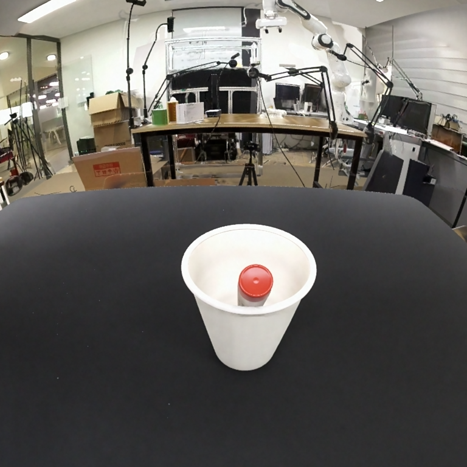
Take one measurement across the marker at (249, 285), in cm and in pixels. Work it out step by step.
Actual span ≈ 1.7 cm
Edges: (237, 285), (273, 285)
Span in pixels = 273 − 237 = 36 px
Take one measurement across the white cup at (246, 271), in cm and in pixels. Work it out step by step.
Actual span ≈ 9.7 cm
Edges: (209, 337), (272, 227)
Span in pixels = √((272 − 209)² + (337 − 227)²) = 127 px
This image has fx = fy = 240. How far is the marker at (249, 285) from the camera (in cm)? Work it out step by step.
Distance from the camera = focal length × actual span ÷ span in pixels = 240 × 1.7 ÷ 36 = 11.3 cm
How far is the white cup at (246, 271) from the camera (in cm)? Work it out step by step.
Distance from the camera = focal length × actual span ÷ span in pixels = 240 × 9.7 ÷ 127 = 18.3 cm
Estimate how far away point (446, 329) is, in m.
0.192
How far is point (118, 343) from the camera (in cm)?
20.5
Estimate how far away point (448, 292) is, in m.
0.241
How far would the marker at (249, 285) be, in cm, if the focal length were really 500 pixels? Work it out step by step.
Distance from the camera = focal length × actual span ÷ span in pixels = 500 × 1.7 ÷ 36 = 23.6 cm
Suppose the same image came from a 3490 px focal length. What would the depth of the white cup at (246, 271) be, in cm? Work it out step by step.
Distance from the camera = focal length × actual span ÷ span in pixels = 3490 × 9.7 ÷ 127 = 266.6 cm
